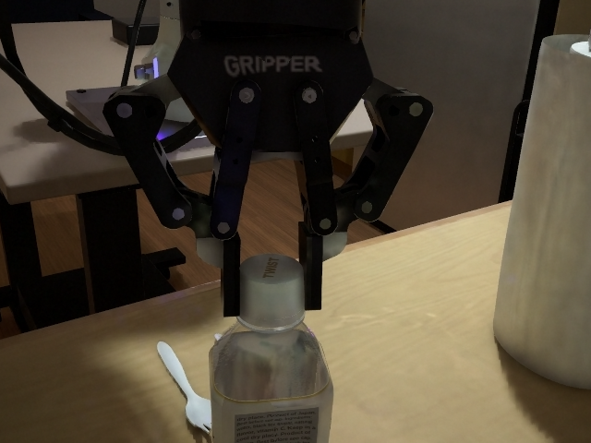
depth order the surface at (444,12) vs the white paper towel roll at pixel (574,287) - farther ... the surface at (444,12)
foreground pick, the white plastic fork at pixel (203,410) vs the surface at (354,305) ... the white plastic fork at pixel (203,410)
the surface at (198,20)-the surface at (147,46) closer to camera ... the surface at (198,20)
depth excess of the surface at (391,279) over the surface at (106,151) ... 343 millimetres
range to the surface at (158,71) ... 945 millimetres
